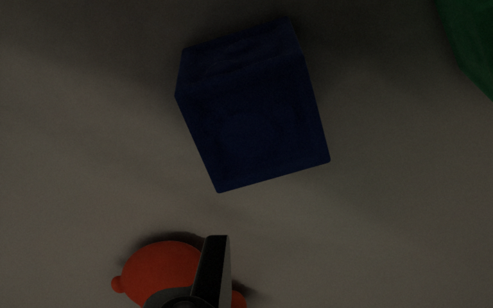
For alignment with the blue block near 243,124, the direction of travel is left.
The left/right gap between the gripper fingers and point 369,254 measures four centimetres right.
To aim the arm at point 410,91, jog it five centimetres right and three centimetres up.
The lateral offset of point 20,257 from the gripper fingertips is eighteen centimetres left.
